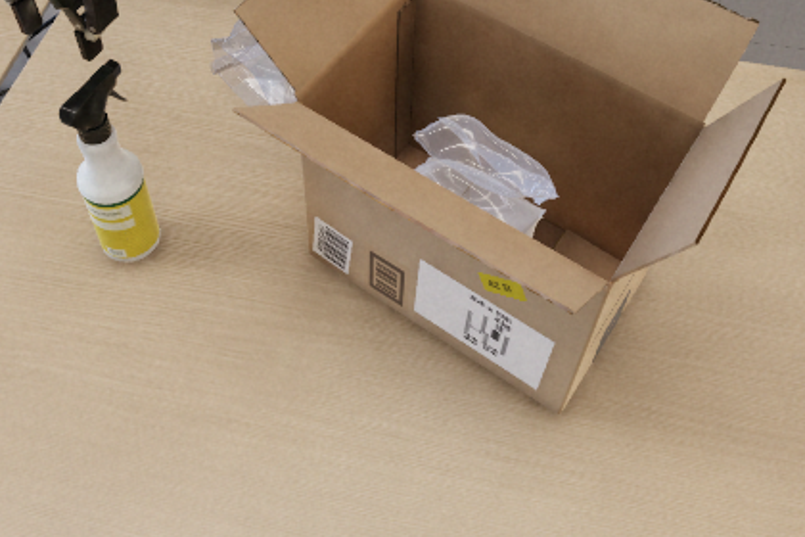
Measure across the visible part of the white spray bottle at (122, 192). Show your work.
Actual size: about 6.4 cm
Edge pixels: (86, 203), (147, 186)
Size in the image = sqrt((147 - 86)^2 + (203 - 186)^2) = 63 px
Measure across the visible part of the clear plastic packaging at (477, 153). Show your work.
Actual size: about 15.4 cm
Edge pixels: (431, 122), (546, 199)
Size in the image = sqrt((546 - 431)^2 + (199 - 122)^2) = 138 px
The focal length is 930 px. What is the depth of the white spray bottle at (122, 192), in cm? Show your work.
Depth = focal length * actual size / size in the image = 930 * 6.4 / 63 = 94.5 cm
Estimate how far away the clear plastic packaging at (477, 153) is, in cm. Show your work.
Depth = focal length * actual size / size in the image = 930 * 15.4 / 138 = 103.8 cm
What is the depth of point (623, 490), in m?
0.901
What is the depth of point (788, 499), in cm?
89.8
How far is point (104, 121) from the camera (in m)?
0.919
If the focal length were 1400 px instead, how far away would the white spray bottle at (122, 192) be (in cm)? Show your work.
Depth = focal length * actual size / size in the image = 1400 * 6.4 / 63 = 142.2 cm
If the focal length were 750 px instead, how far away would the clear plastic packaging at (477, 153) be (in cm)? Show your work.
Depth = focal length * actual size / size in the image = 750 * 15.4 / 138 = 83.7 cm
